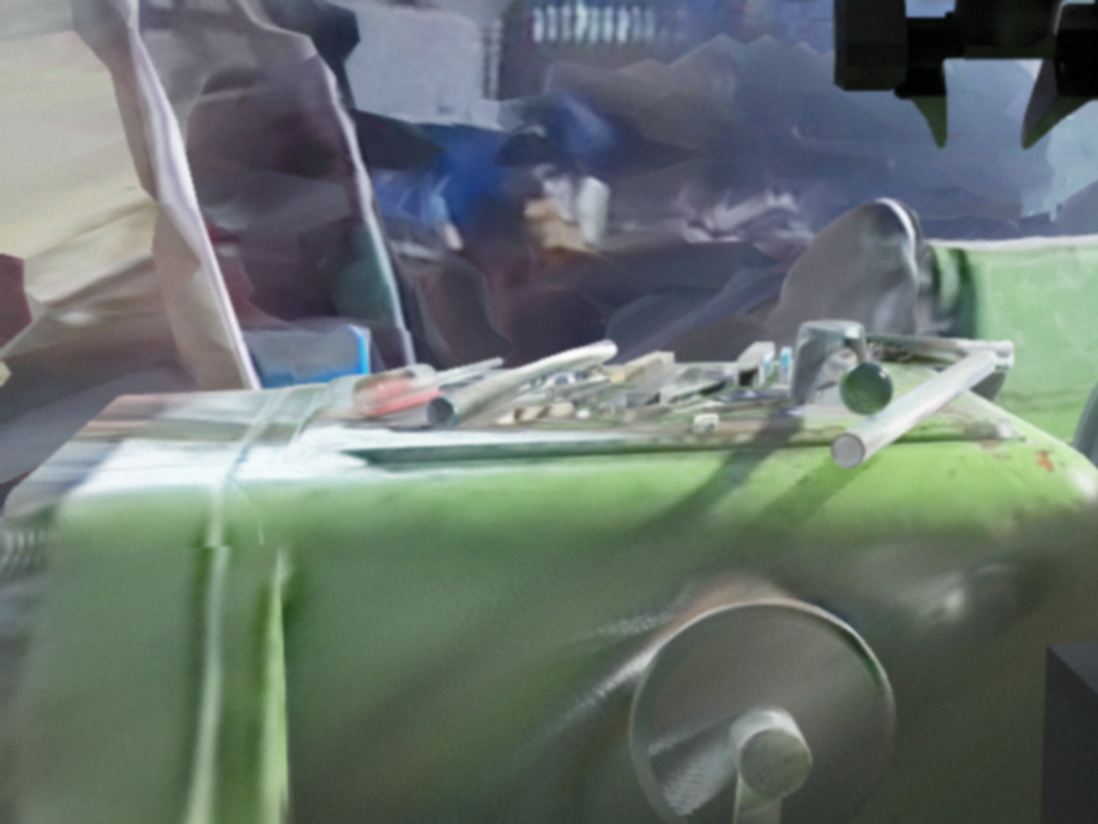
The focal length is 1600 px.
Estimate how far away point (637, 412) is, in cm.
103.1
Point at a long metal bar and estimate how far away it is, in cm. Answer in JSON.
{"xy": [875, 430], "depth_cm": 91.3}
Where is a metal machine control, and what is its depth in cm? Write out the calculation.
Location: (759, 720)
Endpoints: (630, 710), (895, 710)
Size in the image = 895 - 630 = 265 px
True size ≈ 15.9 cm
Distance from the camera = focal length * true size / size in the image = 1600 * 15.9 / 265 = 96.0 cm
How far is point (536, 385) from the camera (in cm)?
111.8
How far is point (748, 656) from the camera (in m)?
0.94
